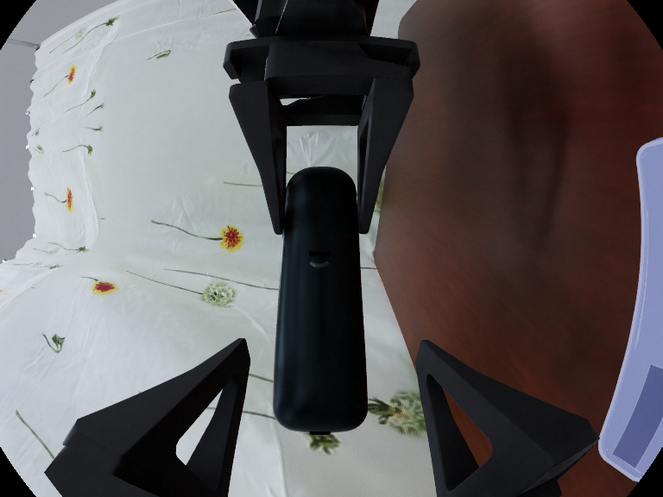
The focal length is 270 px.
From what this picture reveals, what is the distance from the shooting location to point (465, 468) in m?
0.06

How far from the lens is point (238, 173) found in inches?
22.91

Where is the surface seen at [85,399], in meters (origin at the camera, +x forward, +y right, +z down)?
(0.195, -0.313, 0.193)

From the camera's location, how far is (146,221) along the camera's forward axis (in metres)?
0.58

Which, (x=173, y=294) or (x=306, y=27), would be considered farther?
(x=173, y=294)

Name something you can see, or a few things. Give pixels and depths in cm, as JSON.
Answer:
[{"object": "black remote control", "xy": [331, 272], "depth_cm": 12.5}]

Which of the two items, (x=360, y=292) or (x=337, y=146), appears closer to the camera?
(x=360, y=292)

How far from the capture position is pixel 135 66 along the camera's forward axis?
45.2 centimetres

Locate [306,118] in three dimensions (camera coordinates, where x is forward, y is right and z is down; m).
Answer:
(0.157, -0.016, -0.084)

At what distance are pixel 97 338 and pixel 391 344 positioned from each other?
1.519 ft

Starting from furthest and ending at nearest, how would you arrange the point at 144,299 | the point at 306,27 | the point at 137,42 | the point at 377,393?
the point at 137,42 > the point at 144,299 > the point at 377,393 > the point at 306,27

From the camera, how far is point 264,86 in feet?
0.34

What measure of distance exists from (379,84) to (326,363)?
125 mm

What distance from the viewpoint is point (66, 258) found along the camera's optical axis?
46.3 cm

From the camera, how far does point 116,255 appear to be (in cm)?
51.7

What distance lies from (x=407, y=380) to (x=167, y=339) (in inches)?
13.45

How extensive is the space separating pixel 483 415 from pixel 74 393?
0.43m

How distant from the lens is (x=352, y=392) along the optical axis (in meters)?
0.10
